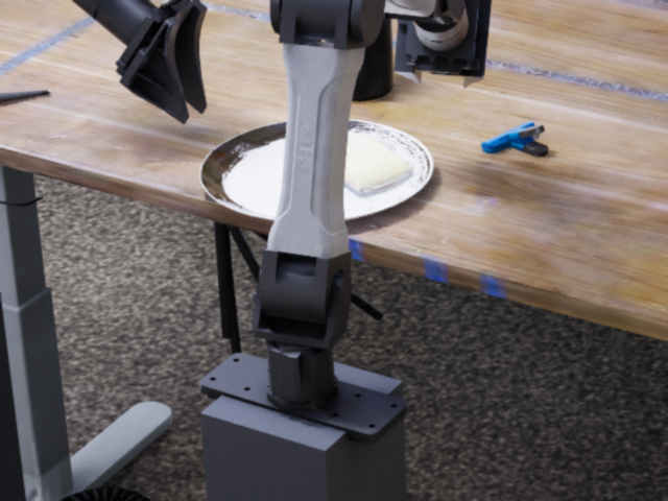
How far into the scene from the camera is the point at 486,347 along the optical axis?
4.06 meters

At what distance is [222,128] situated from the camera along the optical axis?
2.82 m

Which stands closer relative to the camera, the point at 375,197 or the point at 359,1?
the point at 359,1

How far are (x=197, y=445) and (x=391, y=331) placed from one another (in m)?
0.47

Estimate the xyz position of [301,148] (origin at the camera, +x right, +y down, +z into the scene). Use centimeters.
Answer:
(-3.0, -9.4, 220.5)

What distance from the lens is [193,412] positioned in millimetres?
3914

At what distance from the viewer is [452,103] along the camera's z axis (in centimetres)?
285.8

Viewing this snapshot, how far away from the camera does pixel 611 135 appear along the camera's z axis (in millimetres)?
2763

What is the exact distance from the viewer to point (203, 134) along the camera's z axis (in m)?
2.81

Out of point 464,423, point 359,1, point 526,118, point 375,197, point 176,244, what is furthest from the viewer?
point 176,244

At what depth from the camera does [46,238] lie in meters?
4.48

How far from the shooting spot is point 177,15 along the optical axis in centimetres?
270.4

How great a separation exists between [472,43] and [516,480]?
126.3 cm

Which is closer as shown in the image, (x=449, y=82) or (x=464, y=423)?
(x=449, y=82)

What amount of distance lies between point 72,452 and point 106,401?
0.16m

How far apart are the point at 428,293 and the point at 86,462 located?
2.578ft

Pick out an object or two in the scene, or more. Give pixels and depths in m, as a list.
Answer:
- pale yellow sponge (371, 158): 2.669 m

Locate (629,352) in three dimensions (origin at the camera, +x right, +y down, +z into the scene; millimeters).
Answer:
(497, 171, 4025)
